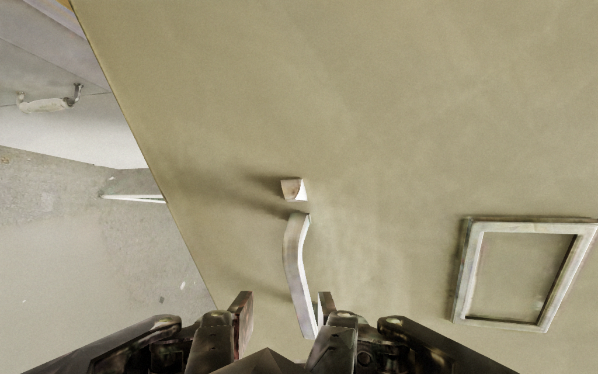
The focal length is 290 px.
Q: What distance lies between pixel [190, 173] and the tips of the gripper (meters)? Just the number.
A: 0.097
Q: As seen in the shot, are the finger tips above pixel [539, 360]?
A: yes
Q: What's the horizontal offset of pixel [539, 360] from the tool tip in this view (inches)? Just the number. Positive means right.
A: 6.7
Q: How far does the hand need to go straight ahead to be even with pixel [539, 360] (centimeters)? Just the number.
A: 3.9
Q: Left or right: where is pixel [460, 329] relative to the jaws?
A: right
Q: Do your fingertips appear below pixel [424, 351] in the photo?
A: no
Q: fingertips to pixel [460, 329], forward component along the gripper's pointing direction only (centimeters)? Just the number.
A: 3.8
